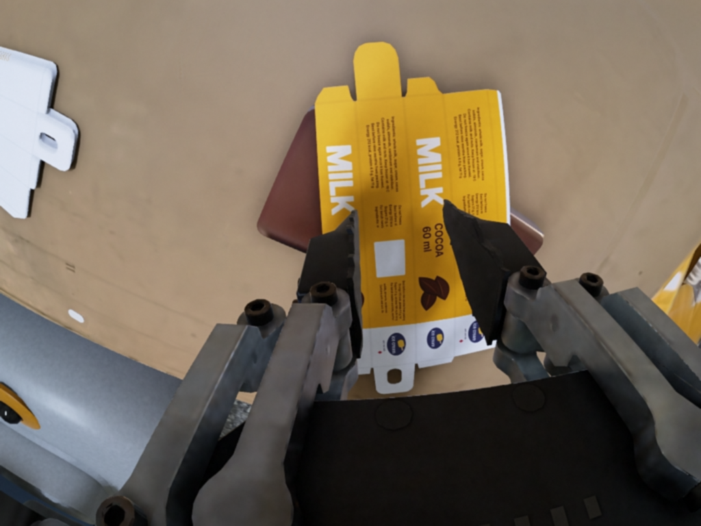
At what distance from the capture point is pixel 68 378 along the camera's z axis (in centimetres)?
30.3

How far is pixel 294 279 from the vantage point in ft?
0.82

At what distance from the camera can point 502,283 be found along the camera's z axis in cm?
7.1

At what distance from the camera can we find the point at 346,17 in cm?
15.1

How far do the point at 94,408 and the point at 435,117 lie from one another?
438mm

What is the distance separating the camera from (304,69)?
16.8cm

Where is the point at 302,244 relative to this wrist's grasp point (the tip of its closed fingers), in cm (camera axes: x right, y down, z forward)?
(-4.7, 0.8, 8.0)

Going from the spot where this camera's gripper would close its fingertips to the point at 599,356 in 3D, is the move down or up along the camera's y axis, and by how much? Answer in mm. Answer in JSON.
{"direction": "down", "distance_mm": 33}

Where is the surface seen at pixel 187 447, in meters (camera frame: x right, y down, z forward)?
(-0.019, 0.022, 0.035)

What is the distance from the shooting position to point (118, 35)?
147 mm

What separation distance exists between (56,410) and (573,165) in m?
0.54

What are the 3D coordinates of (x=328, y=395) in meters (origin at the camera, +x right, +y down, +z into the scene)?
(-0.005, 0.027, 0.070)

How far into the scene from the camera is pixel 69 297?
10.26 inches

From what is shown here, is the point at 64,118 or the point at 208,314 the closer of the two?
the point at 64,118

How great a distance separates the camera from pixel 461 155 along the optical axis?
174 mm

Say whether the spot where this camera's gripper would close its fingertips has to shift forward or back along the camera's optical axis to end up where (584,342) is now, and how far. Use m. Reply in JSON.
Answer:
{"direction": "back", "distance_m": 0.085}

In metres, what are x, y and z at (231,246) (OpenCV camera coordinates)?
(-0.082, -0.012, 0.234)

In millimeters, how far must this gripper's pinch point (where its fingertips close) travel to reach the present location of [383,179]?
58

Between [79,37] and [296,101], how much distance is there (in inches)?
6.09

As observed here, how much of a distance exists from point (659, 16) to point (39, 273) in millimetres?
538

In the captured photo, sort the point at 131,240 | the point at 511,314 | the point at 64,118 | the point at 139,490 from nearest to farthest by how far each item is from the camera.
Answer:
the point at 139,490
the point at 511,314
the point at 64,118
the point at 131,240

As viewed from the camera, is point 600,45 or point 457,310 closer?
point 600,45

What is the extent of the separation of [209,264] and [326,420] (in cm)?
22.2

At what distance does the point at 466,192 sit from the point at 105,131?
23.0 cm

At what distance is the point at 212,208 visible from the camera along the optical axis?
21.7 cm

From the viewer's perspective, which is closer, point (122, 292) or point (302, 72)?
point (302, 72)

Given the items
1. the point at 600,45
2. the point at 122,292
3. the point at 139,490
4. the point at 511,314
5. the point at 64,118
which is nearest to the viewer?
the point at 139,490
